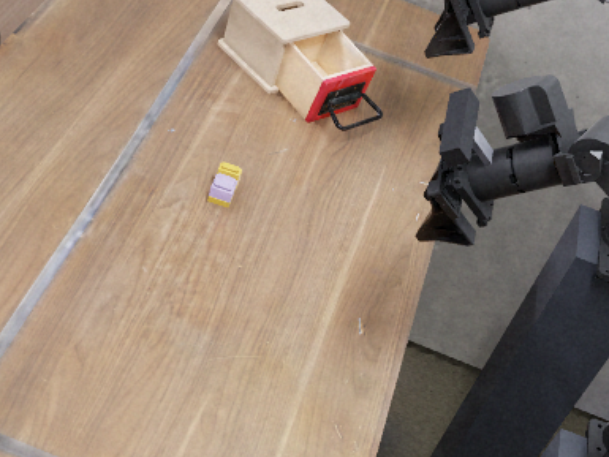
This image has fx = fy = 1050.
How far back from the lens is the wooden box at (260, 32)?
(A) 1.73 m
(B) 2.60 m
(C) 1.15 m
A

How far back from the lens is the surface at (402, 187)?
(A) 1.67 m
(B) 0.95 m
A

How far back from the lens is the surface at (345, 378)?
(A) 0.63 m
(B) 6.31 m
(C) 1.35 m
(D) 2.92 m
C

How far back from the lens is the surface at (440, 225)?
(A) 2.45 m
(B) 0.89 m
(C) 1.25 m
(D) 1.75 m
C

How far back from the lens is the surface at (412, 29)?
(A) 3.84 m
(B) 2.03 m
B

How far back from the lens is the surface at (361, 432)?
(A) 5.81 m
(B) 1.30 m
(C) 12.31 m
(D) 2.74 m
B

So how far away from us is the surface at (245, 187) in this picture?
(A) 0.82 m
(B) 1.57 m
B

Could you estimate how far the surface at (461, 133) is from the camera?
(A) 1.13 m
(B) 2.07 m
A

